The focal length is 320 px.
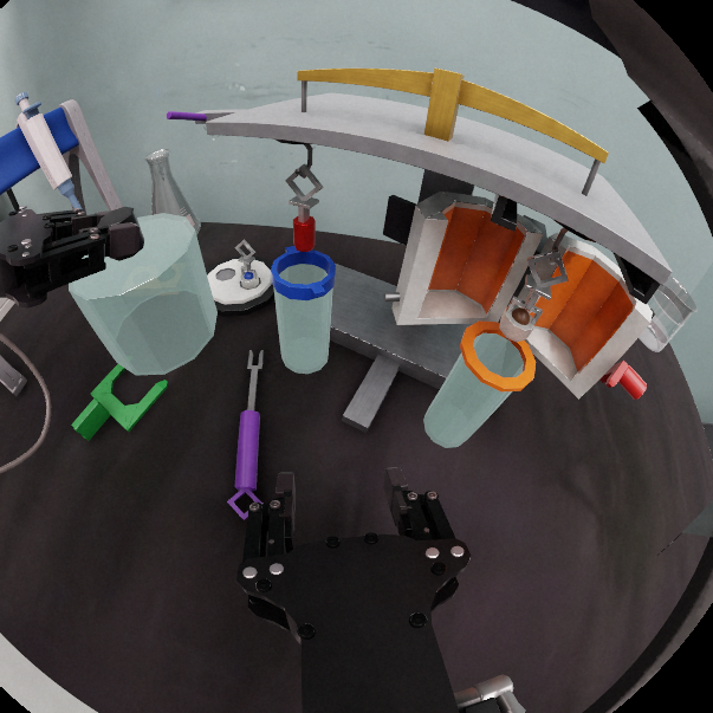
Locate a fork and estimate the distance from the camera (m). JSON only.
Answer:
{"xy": [244, 453], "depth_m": 0.232}

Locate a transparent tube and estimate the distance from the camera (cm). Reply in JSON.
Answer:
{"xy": [481, 381], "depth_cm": 18.9}

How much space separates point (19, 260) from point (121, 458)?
209 mm

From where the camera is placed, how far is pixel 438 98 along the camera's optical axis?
0.107 m

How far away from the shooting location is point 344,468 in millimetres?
252

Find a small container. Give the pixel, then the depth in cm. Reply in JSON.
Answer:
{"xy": [518, 331], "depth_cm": 17.4}

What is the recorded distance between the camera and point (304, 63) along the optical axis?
0.411m

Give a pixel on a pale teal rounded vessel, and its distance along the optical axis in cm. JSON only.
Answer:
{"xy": [155, 328], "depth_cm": 16.8}

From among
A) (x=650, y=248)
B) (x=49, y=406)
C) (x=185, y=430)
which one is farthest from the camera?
(x=185, y=430)

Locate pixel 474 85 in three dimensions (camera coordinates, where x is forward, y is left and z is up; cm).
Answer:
(9.8, -5.5, 11.5)

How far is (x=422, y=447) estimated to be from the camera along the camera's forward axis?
0.271m

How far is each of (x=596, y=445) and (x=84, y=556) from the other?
0.513 metres

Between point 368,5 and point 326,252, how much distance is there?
474 millimetres

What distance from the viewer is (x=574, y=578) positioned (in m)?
0.199

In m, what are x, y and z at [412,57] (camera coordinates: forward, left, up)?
(0.389, -0.118, 0.523)

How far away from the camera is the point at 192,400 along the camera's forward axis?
0.886ft

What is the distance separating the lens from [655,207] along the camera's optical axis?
48.3 cm

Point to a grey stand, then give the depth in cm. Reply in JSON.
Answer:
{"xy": [459, 247], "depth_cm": 20.7}

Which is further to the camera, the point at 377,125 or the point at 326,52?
the point at 326,52

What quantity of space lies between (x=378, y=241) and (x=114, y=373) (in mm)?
393

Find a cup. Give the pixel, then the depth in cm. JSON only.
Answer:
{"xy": [298, 323], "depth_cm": 24.7}

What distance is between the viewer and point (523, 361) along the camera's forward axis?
204 mm
